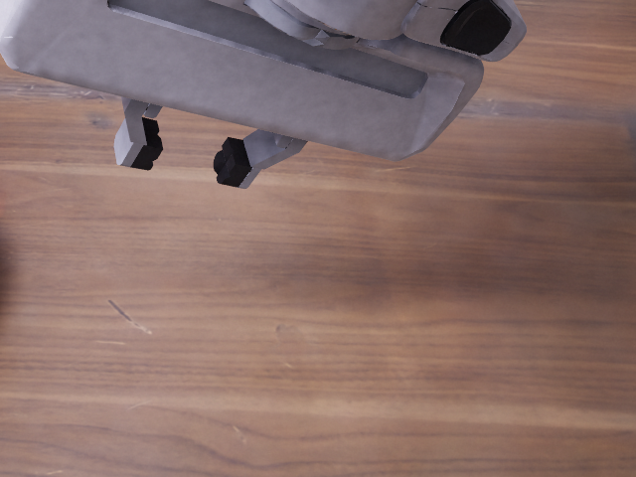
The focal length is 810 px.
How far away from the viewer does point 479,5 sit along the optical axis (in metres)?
0.304

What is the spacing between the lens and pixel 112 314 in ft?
1.705

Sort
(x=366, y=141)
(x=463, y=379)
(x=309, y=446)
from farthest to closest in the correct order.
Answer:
(x=463, y=379), (x=309, y=446), (x=366, y=141)

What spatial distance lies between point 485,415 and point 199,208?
240mm

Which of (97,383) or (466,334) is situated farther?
(466,334)

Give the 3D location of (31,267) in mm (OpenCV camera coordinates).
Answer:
(-190, 19, 536)

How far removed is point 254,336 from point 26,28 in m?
0.281

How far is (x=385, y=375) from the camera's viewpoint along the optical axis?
507 millimetres

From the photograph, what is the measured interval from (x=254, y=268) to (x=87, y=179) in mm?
142

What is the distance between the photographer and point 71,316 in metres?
0.517

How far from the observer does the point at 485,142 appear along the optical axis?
627 mm

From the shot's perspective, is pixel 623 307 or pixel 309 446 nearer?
pixel 309 446

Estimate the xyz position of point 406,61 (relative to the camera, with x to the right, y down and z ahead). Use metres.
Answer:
(0.037, -0.074, 0.338)

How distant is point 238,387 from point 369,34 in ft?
0.895

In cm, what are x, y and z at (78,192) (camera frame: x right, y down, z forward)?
(-17.0, -3.3, 57.5)

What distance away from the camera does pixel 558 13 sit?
28.49 inches

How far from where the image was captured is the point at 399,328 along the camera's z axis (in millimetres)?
527

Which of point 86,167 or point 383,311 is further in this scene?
point 86,167

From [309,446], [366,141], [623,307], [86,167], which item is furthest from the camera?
[86,167]

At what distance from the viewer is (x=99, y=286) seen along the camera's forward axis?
1.743 feet

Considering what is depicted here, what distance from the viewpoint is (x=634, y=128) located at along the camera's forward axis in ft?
2.120

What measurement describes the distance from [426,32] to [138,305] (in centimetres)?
29.6

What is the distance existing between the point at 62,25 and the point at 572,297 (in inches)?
15.40
